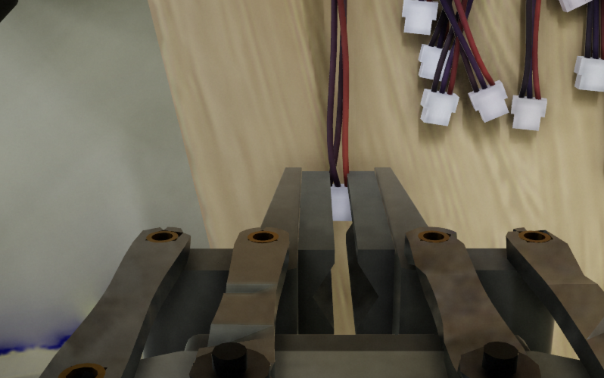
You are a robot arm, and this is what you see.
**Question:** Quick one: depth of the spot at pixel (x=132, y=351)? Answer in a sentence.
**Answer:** The camera is 10.5 cm from the spot at pixel (x=132, y=351).

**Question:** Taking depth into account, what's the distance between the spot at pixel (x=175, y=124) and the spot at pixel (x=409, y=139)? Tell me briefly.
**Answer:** Estimated: 78.8 cm.

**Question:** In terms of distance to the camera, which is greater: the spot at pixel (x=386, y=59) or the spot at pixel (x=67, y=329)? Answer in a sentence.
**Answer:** It would be the spot at pixel (x=67, y=329).

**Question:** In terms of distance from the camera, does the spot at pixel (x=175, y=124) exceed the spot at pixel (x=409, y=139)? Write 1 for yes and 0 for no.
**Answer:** 1

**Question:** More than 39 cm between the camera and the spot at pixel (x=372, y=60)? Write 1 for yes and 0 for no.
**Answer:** 0

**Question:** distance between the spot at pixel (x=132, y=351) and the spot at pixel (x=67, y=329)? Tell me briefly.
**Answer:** Approximately 105.0 cm.

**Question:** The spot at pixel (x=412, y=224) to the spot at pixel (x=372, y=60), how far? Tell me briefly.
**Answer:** About 8.0 cm, straight-line.

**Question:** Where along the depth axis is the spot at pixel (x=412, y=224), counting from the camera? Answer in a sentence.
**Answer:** It's roughly 16.5 cm from the lens.

